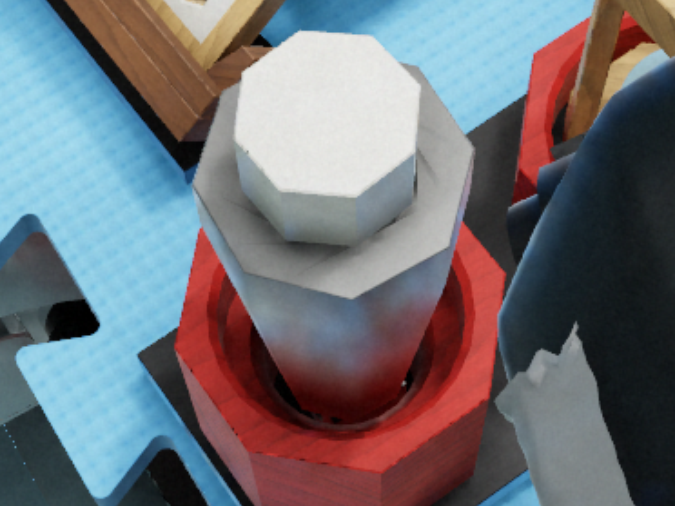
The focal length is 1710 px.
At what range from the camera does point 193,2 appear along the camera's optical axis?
1.134 feet

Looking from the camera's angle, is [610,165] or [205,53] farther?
[205,53]

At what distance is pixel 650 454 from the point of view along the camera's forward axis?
10.9cm

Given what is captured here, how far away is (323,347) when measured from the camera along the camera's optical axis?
0.253 metres

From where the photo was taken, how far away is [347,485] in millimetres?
286

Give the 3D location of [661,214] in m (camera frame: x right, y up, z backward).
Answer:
(0.021, 0.003, -0.113)

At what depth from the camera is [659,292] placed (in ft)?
0.365

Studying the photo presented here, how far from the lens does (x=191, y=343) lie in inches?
11.18

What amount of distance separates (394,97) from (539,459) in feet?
0.355

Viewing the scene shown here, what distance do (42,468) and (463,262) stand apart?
453 mm

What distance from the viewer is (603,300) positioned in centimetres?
11.5

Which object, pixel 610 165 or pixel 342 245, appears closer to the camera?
pixel 610 165

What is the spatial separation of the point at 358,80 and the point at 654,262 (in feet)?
0.364

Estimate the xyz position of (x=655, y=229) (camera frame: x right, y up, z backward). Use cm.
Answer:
(2.1, 0.2, -11.3)

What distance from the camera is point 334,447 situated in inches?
10.91

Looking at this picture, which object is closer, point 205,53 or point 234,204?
point 234,204
